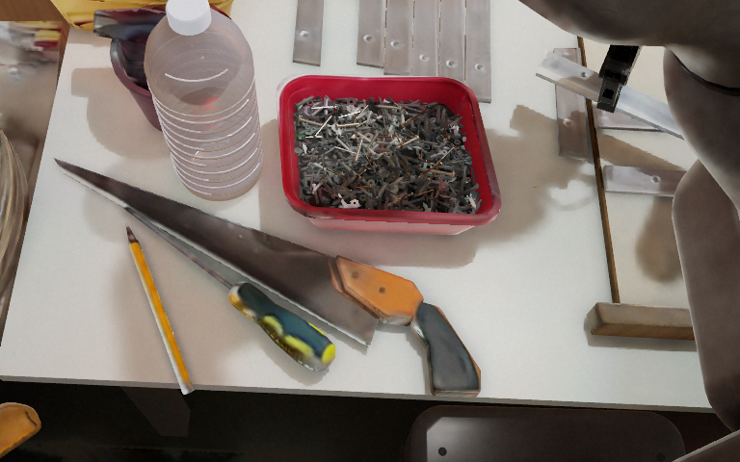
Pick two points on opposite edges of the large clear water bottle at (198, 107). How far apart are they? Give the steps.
True size ≈ 8.7 cm
Opposite edges: (157, 114), (257, 97)
Apparent size = sqrt((257 - 157)^2 + (114 - 97)^2) = 101 px
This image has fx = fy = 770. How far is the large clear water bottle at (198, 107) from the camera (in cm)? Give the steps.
Distance from the camera = focal length * true size / apparent size = 770 * 8.7 / 101 = 66.3 cm
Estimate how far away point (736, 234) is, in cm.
40.7
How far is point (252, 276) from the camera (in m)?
0.736
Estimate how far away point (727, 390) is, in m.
0.413
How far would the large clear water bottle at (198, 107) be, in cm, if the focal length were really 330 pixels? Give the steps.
Distance from the camera = focal length * true size / apparent size = 330 * 8.7 / 101 = 28.4 cm
